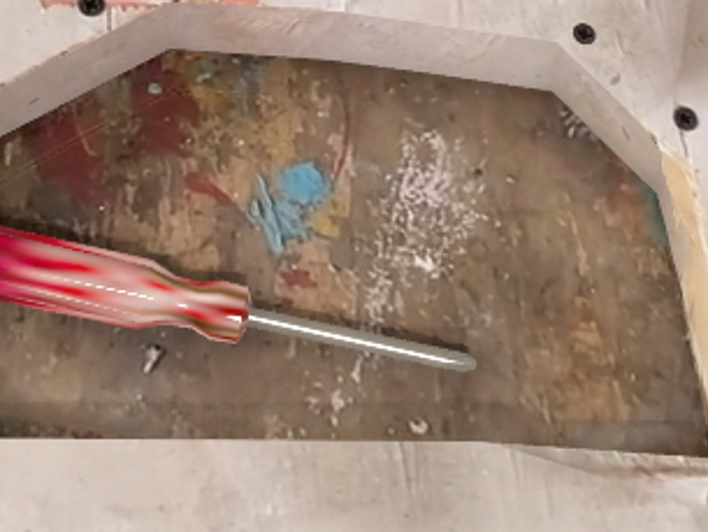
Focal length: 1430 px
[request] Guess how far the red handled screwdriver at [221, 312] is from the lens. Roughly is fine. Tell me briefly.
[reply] About 0.43 m from the camera.
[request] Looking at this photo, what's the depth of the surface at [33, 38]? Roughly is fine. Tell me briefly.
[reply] Roughly 0.44 m.
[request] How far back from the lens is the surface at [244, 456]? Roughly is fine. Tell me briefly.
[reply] It's 0.40 m away.
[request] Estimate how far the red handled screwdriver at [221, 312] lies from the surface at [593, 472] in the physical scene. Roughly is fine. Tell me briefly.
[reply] It comes to 0.12 m.
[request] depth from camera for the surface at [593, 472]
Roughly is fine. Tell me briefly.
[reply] The surface at [593, 472] sits about 0.41 m away.
